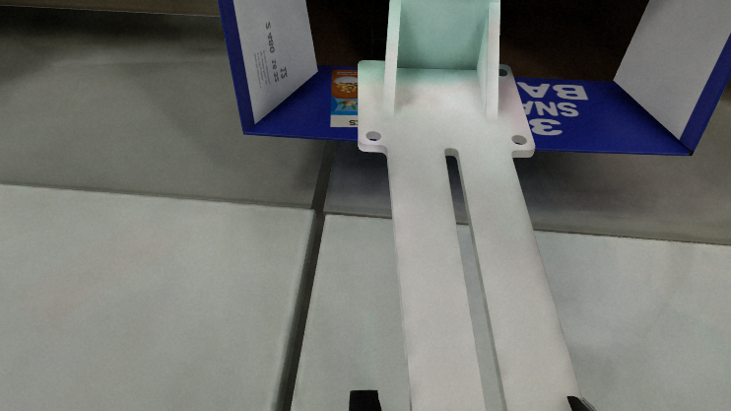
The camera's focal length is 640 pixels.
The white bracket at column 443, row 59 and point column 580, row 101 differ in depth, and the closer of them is the white bracket at column 443, row 59.
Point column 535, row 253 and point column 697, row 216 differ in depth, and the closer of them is point column 535, row 253.
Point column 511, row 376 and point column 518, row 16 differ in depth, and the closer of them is point column 511, row 376.
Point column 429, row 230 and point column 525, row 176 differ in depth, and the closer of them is point column 429, row 230.
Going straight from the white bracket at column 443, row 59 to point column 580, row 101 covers 16 cm.
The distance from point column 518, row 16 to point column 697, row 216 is 22 cm.
